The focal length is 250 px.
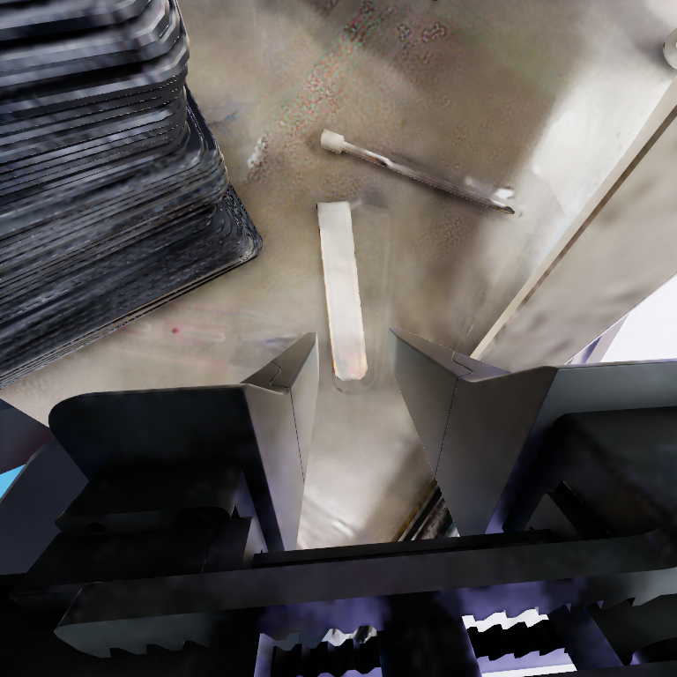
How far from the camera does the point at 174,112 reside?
57 mm

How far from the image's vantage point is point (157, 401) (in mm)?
35

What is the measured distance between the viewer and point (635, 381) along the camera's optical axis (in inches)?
1.53

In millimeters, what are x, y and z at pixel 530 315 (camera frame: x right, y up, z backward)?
(61, 7, -80)

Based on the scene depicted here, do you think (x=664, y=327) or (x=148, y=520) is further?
(x=664, y=327)

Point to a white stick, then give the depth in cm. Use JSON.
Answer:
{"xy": [343, 245], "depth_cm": 13.5}

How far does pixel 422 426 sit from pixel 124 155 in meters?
0.113

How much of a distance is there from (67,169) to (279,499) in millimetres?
93

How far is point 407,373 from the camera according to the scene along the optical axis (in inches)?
3.52

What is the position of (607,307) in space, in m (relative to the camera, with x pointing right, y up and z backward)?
(0.074, 0.009, -0.070)

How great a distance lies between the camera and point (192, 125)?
74 millimetres

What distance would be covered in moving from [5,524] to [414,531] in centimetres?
56.2

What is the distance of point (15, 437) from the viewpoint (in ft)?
1.262

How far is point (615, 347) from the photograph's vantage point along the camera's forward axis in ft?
0.307

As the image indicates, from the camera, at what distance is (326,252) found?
134 millimetres

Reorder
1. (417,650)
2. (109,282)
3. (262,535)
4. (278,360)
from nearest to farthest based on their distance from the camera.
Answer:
(417,650), (262,535), (278,360), (109,282)

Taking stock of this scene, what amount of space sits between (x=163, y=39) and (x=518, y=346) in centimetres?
11.8

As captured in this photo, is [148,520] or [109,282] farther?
[109,282]
